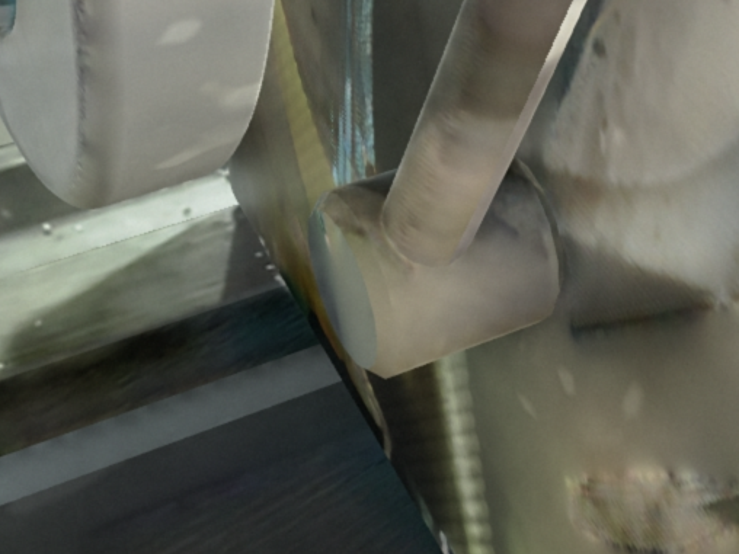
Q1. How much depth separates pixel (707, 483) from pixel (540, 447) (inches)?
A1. approx. 2.2 inches

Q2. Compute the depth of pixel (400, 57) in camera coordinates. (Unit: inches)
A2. approx. 10.0 inches

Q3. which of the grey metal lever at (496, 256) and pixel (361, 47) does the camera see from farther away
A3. pixel (361, 47)

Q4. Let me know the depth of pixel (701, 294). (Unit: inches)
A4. approx. 7.1 inches

